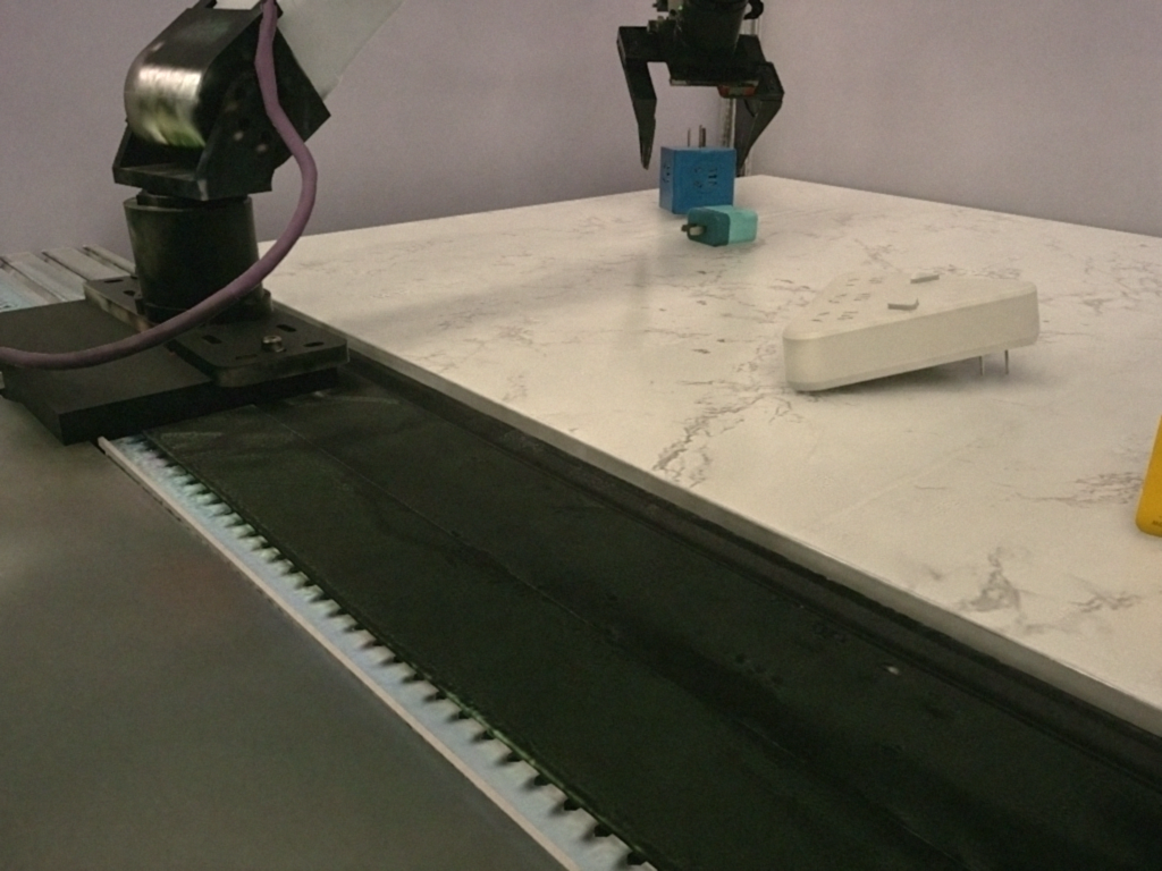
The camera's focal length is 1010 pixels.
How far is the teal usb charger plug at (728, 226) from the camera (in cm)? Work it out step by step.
True size: about 6.4 cm
Opposite edges: (680, 226), (756, 226)
Apparent size = 756 - 680 = 76 px
Distance = focal length * true size / apparent size = 1010 * 6.4 / 76 = 85.1 cm
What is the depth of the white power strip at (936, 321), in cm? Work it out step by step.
True size: about 13.4 cm
Opposite edges: (781, 335), (1039, 313)
Apparent size = sqrt((1039 - 781)^2 + (335 - 313)^2) = 259 px
Distance = focal length * true size / apparent size = 1010 * 13.4 / 259 = 52.3 cm
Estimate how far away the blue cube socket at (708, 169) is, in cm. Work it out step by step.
True size: about 7.4 cm
Opposite edges: (660, 169), (735, 169)
Apparent size = 735 - 660 = 75 px
Distance = focal length * true size / apparent size = 1010 * 7.4 / 75 = 99.7 cm
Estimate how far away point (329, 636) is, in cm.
30.6
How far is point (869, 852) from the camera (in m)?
0.229
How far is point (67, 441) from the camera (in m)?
0.428
